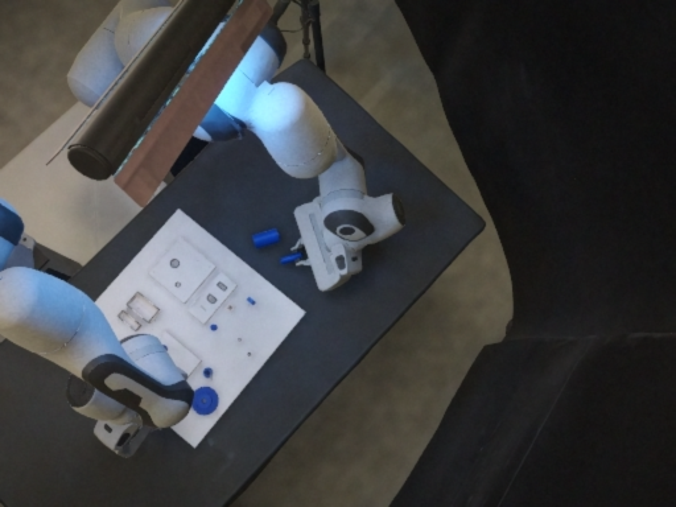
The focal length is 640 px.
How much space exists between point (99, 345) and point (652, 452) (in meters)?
0.866

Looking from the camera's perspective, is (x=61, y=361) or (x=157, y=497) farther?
(x=157, y=497)

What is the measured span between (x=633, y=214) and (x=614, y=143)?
16.5 centimetres

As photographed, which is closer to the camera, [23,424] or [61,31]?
[23,424]

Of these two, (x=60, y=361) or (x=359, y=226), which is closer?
(x=60, y=361)

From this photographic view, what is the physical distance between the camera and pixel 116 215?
2020mm

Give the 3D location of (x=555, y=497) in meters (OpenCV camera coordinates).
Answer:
(0.400, 0.449, 1.187)

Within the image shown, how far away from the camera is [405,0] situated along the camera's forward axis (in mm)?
2361

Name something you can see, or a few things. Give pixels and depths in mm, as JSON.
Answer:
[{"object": "light fixture", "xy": [99, 160], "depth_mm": 636}, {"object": "large blue gear", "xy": [200, 398], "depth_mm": 1412}, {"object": "large blue cylinder", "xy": [273, 238], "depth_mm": 1480}]

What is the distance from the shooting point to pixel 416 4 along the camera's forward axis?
228.9 cm

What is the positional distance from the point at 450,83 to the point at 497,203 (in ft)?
1.473

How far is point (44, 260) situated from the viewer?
1460 mm

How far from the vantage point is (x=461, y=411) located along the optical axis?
2009 mm

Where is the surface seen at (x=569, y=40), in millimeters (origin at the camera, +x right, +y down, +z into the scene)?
(531, -488, 1475)

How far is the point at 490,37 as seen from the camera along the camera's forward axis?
1848 millimetres

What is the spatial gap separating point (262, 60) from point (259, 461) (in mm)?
873

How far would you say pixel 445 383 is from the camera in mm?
2218

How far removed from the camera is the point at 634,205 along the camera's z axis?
1.428 m
